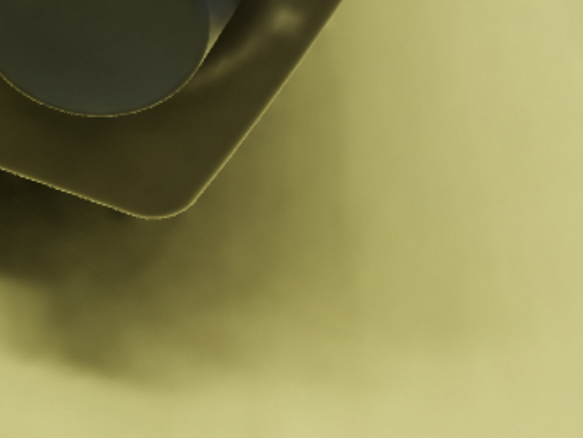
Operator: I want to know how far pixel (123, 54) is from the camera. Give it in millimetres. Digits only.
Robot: 156
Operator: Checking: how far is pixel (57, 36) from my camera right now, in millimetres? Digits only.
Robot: 154
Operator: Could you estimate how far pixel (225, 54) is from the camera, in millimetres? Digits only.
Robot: 176
